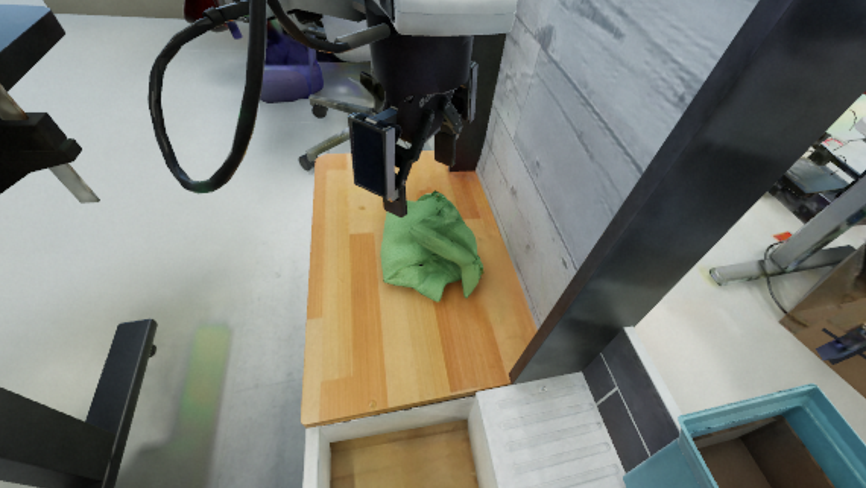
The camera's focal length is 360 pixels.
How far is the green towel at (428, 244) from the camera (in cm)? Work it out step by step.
Real span ≈ 13.3 cm
Edges: (421, 196), (437, 302)
Apparent span = √((437 − 421)² + (302 − 196)²) = 107 px
Depth = focal length × real span ÷ apparent span = 360 × 13.3 ÷ 107 = 44.7 cm
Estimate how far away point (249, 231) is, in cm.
116.2
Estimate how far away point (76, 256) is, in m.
1.030
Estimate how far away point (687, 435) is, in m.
0.191
